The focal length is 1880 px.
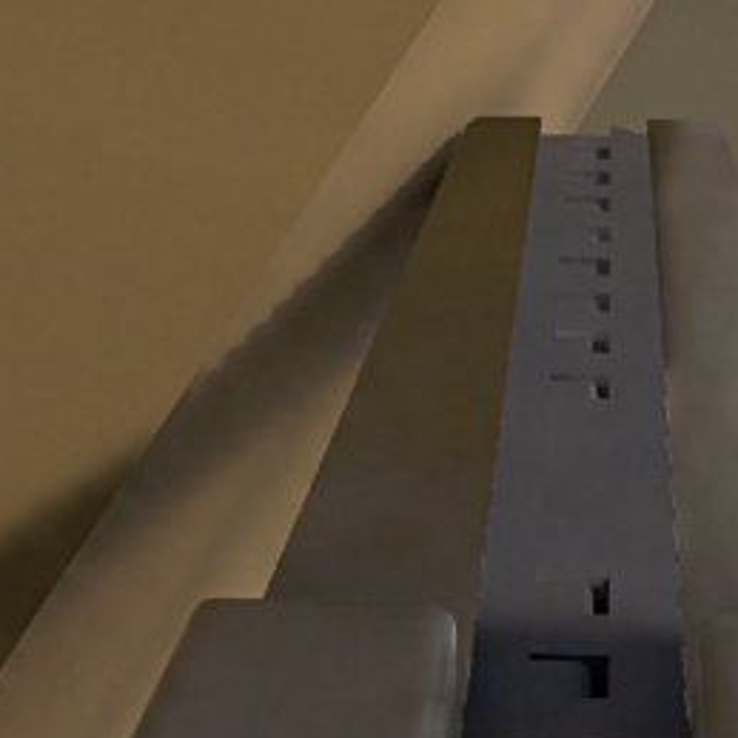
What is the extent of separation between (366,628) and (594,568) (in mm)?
12

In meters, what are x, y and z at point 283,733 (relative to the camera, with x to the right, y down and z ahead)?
(-0.002, 0.007, 0.037)

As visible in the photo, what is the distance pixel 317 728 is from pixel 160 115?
4.4 centimetres

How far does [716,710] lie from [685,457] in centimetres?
2.0

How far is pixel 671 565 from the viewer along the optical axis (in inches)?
2.00

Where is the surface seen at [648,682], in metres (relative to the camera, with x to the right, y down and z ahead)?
(0.007, 0.008, 0.045)

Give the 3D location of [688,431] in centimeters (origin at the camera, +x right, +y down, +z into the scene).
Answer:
(1.0, 0.2, 5.8)

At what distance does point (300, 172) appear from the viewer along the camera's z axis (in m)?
0.075

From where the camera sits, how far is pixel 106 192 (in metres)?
0.076

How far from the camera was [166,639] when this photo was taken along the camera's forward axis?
89 mm

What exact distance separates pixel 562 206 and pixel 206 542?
23 millimetres

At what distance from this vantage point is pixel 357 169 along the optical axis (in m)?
0.079

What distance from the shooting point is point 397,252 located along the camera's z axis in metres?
0.093

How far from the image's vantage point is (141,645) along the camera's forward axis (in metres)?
0.085

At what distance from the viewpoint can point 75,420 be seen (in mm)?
72

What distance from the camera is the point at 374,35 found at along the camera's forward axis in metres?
0.077
